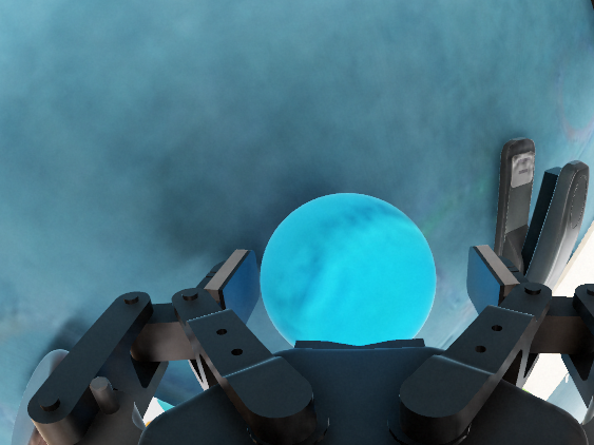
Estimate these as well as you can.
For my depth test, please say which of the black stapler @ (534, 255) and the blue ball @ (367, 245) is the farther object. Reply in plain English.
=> Depth comparison of the black stapler @ (534, 255) and the blue ball @ (367, 245): the farther is the black stapler.
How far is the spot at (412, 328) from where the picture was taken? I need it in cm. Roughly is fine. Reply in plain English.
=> From the lens, the spot at (412, 328) is about 12 cm away.
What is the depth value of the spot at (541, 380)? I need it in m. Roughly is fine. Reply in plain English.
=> The distance from the camera to the spot at (541, 380) is 0.35 m.
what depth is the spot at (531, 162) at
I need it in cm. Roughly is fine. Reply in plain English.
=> The camera is separated from the spot at (531, 162) by 20 cm.
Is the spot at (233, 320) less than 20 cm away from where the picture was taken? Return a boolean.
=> True
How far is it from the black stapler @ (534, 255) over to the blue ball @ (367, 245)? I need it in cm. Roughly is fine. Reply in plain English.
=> The black stapler @ (534, 255) and the blue ball @ (367, 245) are 14 cm apart.
